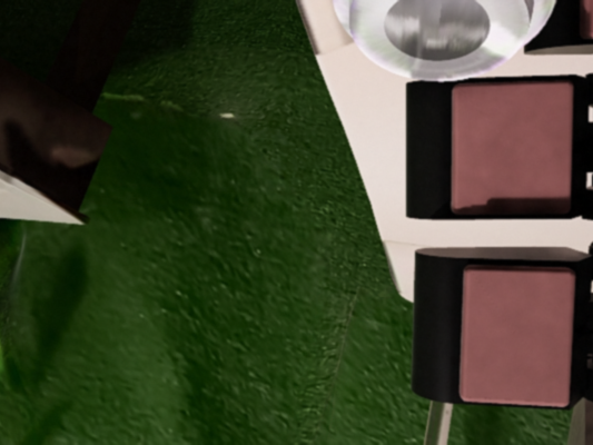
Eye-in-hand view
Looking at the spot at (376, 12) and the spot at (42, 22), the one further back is the spot at (42, 22).
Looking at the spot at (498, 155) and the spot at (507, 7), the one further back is the spot at (498, 155).
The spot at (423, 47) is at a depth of 11.2 cm.
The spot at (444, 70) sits 11.2 cm from the camera.
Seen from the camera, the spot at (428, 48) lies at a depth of 11.2 cm.
